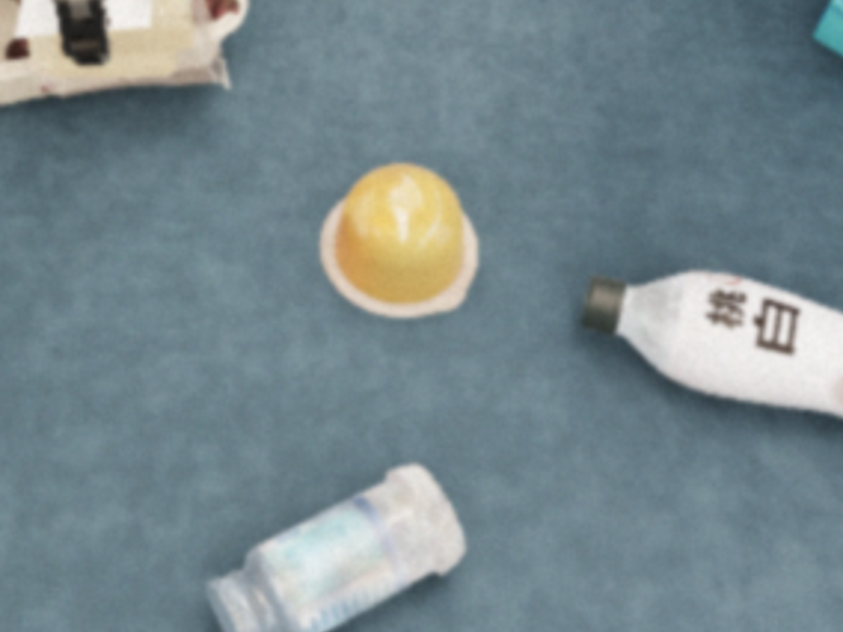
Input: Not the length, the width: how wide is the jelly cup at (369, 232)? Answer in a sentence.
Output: The estimated width of the jelly cup at (369, 232) is 91 millimeters.
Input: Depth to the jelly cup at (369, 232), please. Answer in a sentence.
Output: Along the camera's viewing axis, the jelly cup at (369, 232) is 887 millimeters out.
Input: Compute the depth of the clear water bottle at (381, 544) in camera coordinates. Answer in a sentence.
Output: The camera depth at the clear water bottle at (381, 544) is 778 millimeters.
